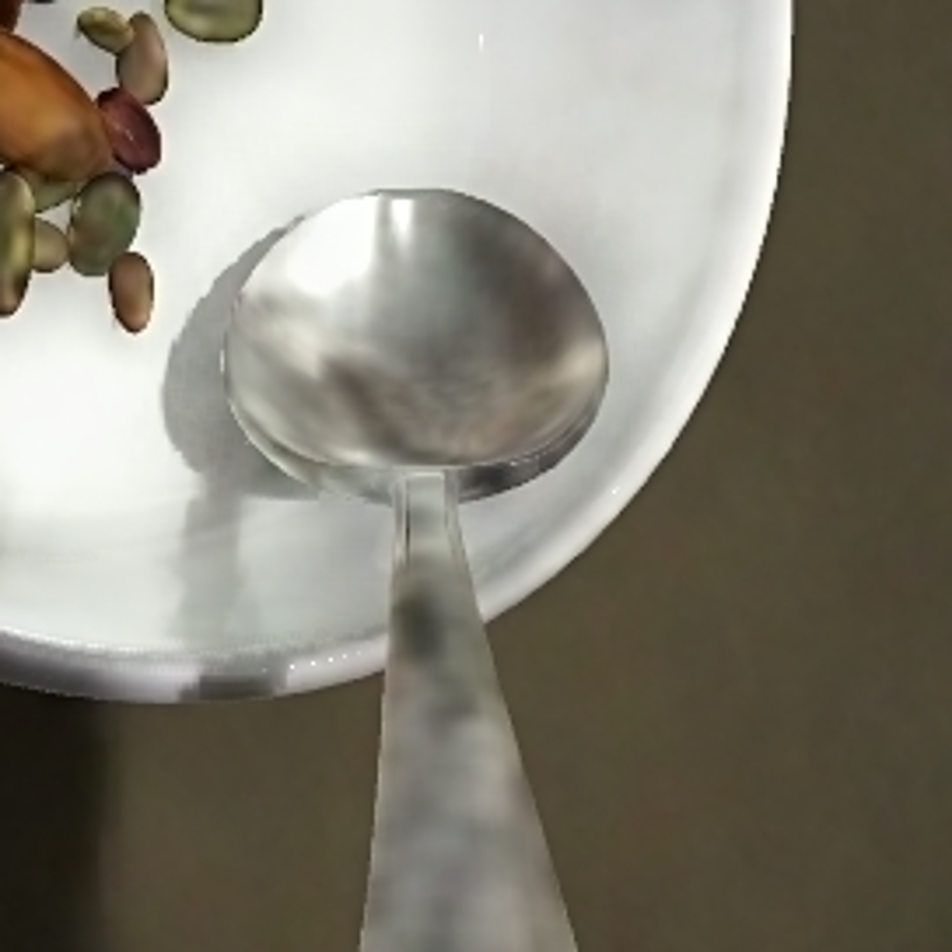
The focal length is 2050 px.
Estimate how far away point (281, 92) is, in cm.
25.2
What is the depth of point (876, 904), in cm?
34.8
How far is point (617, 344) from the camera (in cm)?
23.5
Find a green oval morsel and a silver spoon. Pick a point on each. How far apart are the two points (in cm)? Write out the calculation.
Green oval morsel: pixel (12, 278), depth ~ 22.4 cm
Silver spoon: pixel (477, 313), depth ~ 22.7 cm
Gap across the image ~ 5.1 cm
Depth gap = 22.7 - 22.4 = 0.3 cm
Straight-line distance = sqrt(gap across the image**2 + depth gap**2) = sqrt(5.1**2 + 0.3**2) = 5.1 cm
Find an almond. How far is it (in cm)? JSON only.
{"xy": [8, 92], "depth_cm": 22.4}
